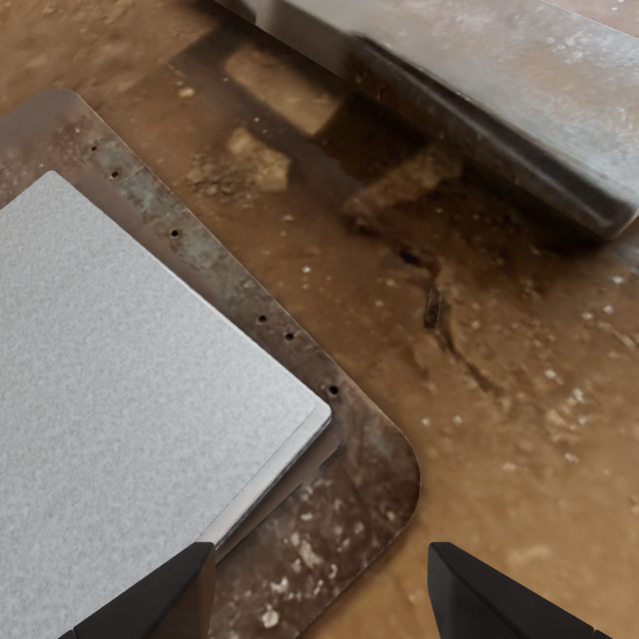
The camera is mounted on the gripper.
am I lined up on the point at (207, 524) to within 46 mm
no
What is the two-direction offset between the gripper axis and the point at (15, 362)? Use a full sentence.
The end effector points straight at the point at (15, 362) after shifting 202 mm to the left and 1 mm up.
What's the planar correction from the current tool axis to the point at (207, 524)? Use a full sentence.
To line the gripper up with the point at (207, 524) in its own frame, it should move 55 mm to the left and 77 mm down.
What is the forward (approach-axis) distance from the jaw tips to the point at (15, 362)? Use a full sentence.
Along the gripper's pointing direction, the point at (15, 362) lies ahead of the fingertips by 239 mm.
